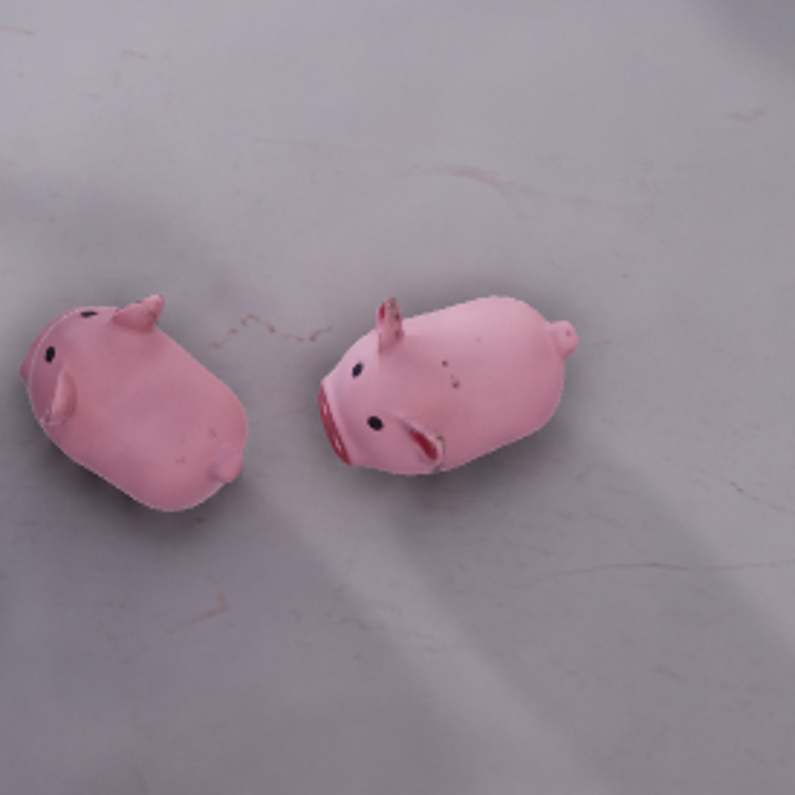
i wonder if the pink plastic toy at (195, 435) is wider than 0.02 m
True or false?
True.
What distance is the pink plastic toy at (195, 435) from the camera at? A rough figure will do.
About 1.2 m.
